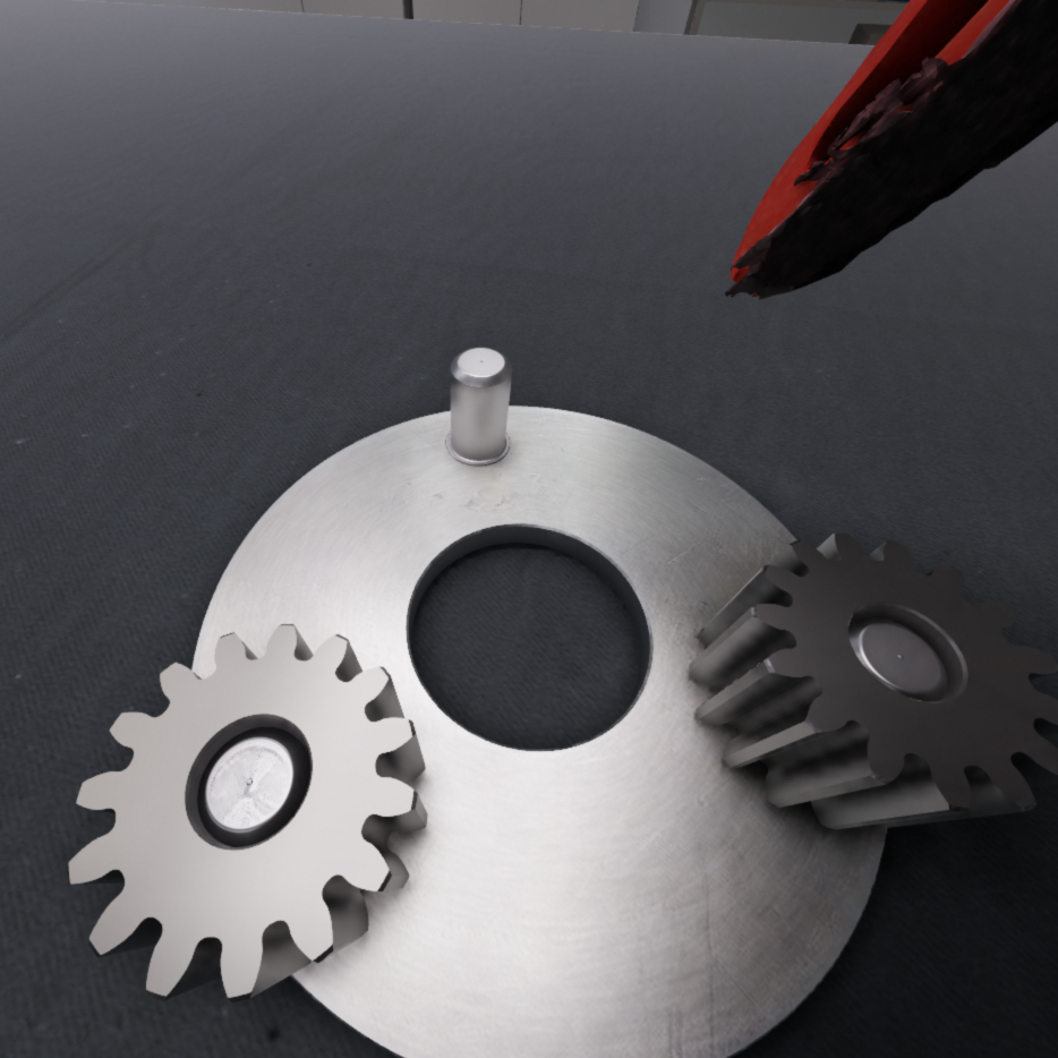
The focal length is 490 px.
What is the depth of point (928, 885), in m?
0.084
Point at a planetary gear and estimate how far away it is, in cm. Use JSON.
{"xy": [927, 752], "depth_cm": 6.3}
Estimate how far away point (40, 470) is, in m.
0.138
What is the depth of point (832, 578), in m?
0.078
